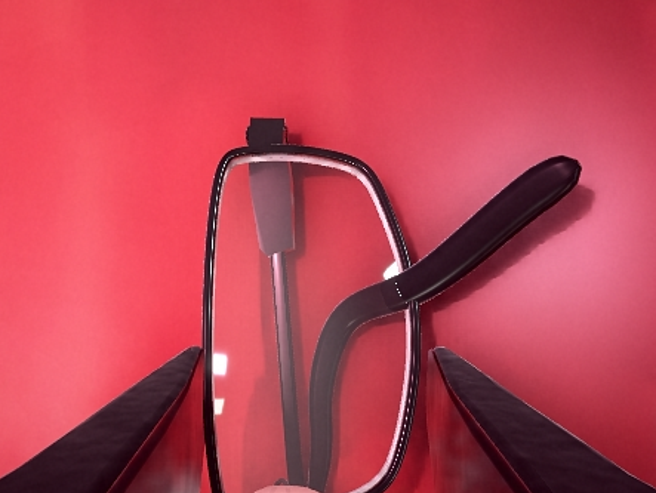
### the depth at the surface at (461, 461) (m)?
0.090 meters

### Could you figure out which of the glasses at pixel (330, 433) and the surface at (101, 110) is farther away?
The surface at (101, 110)

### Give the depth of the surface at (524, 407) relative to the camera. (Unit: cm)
9.0 centimeters

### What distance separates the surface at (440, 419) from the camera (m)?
0.100 meters

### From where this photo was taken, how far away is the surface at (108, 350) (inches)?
5.3 inches

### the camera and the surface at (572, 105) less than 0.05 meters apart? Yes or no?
No

